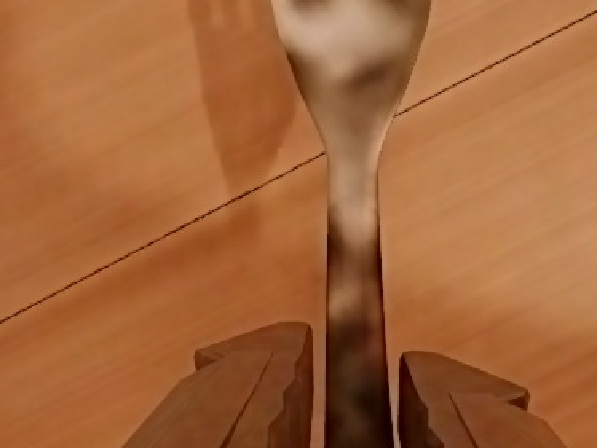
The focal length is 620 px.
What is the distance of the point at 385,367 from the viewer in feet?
0.289

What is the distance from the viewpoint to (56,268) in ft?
0.554

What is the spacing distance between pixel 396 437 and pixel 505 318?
0.043m

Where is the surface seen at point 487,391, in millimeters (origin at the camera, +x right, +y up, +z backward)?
(22, -19, -68)

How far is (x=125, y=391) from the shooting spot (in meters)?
0.166

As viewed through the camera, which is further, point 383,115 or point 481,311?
point 481,311

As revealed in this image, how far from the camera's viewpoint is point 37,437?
16.8 centimetres

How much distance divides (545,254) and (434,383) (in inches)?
3.86

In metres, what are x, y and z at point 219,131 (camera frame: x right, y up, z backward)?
(-0.020, 0.023, -0.166)

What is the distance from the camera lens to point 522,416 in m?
0.066

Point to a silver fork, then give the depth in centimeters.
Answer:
(339,5), 10.0 centimeters

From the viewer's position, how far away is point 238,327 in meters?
0.163

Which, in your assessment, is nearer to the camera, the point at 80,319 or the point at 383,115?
the point at 383,115

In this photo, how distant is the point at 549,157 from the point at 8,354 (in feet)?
0.491

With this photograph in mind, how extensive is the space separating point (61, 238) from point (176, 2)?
6.7 cm

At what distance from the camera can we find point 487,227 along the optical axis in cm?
15.7

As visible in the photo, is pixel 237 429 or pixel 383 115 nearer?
pixel 237 429

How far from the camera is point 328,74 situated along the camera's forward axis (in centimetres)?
9.7
